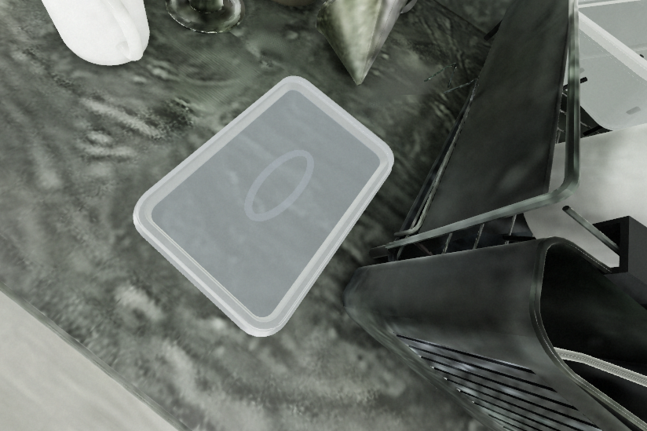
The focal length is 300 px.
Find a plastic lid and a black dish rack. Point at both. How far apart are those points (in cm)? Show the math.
Plastic lid: pixel (300, 206), depth ~ 27.7 cm
Black dish rack: pixel (503, 134), depth ~ 20.2 cm
Difference across the image ~ 14.4 cm
Depth difference = 27.7 - 20.2 = 7.5 cm
Distance = sqrt(difference across the image**2 + depth difference**2) = sqrt(14.4**2 + 7.5**2) = 16.2 cm
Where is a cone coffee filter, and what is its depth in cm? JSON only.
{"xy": [371, 9], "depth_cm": 28.8}
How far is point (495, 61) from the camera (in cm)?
31.1
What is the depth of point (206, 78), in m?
0.314
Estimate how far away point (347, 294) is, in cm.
24.1
